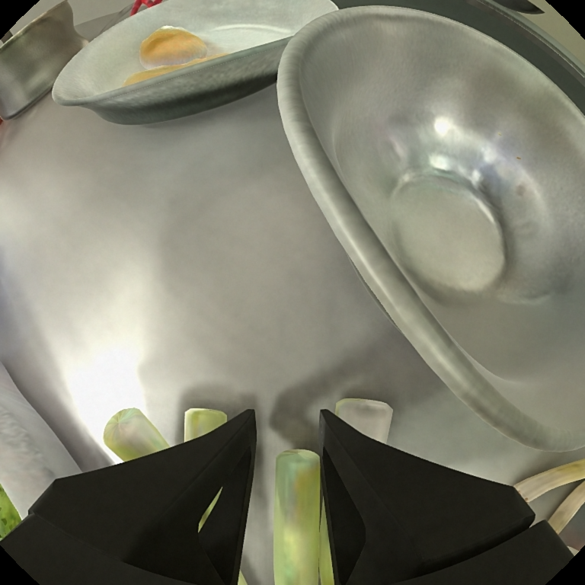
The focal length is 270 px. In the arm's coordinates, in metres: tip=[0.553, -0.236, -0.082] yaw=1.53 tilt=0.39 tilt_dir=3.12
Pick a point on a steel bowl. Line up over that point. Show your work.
Steel bowl: at (506, 287)
Spot straight below the gripper: (288, 417)
Offset right in the picture ≈ 0.114 m
Offset up in the picture ≈ 0.056 m
Picture right, in the arm's axes = (cos(yaw), sin(yaw)) = (cos(1.53), sin(1.53)) = (0.041, 0.999)
Picture up, in the arm's axes = (-sin(yaw), cos(yaw)) = (-0.999, 0.041)
Move = offset right × picture right + offset up × picture up = 0.114 × (0.041, 0.999) + 0.056 × (-0.999, 0.041) = (-0.051, 0.116) m
New position = tip + move = (0.553, -0.236) + (-0.051, 0.116) = (0.502, -0.120) m
Distance to move = √((-0.051)² + 0.116²) = 0.127 m
Lined up already (within 0.02 m)? 0.127 ≥ 0.02, so no
